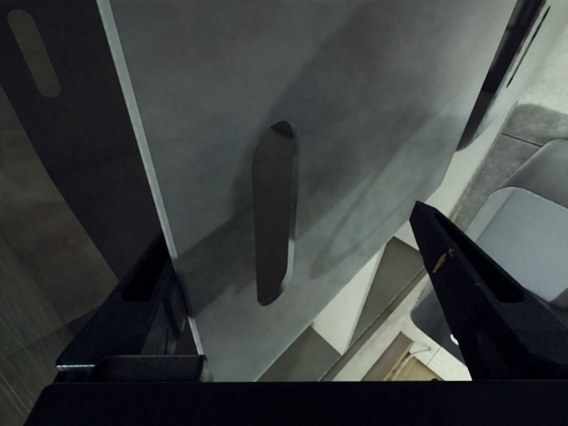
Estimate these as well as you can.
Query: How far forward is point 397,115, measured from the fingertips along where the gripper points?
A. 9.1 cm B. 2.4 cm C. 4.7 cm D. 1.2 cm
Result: C.
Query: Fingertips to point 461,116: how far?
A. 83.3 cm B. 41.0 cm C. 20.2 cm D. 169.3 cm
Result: C.
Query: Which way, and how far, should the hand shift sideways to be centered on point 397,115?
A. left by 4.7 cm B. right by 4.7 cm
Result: B.
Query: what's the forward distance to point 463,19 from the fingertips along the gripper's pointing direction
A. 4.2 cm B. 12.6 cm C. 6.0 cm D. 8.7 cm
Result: D.
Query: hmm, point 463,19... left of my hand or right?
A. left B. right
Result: B.
